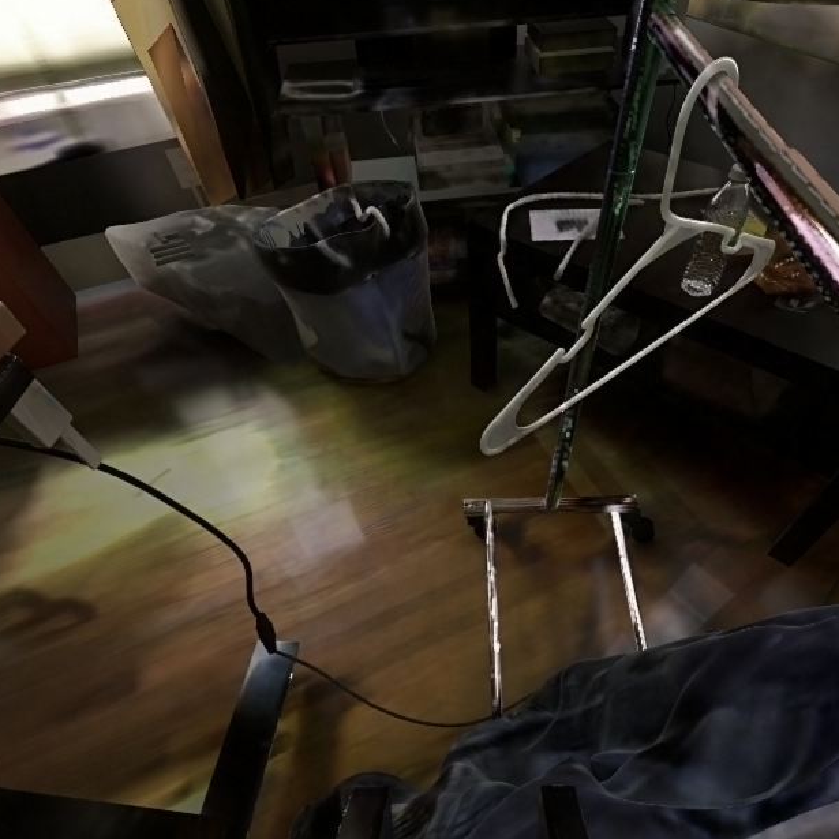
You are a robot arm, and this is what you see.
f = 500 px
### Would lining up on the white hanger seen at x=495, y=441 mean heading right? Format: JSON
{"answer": true}

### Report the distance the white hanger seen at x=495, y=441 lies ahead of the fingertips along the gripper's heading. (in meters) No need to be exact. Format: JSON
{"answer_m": 0.35}

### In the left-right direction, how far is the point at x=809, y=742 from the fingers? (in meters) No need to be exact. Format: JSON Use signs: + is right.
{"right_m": 0.15}

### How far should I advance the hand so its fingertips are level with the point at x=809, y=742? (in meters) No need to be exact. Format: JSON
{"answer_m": 0.12}

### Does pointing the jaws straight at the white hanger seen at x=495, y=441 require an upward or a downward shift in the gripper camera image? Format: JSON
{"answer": "up"}

